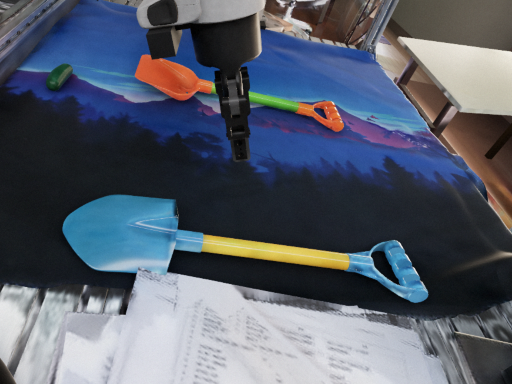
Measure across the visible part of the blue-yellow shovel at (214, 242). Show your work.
Real span ≈ 40.5 cm
Opposite edges: (62, 227), (411, 262)
Apparent span = sqrt((411 - 62)^2 + (262 - 227)^2) = 351 px
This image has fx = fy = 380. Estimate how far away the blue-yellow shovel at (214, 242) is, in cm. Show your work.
Distance = focal length * real span / apparent span = 380 * 40.5 / 351 = 43.8 cm
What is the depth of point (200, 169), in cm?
54.3
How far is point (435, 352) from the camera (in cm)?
39.5
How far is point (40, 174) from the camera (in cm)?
47.2
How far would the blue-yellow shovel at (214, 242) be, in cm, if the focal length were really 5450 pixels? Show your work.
Distance = focal length * real span / apparent span = 5450 * 40.5 / 351 = 628.8 cm
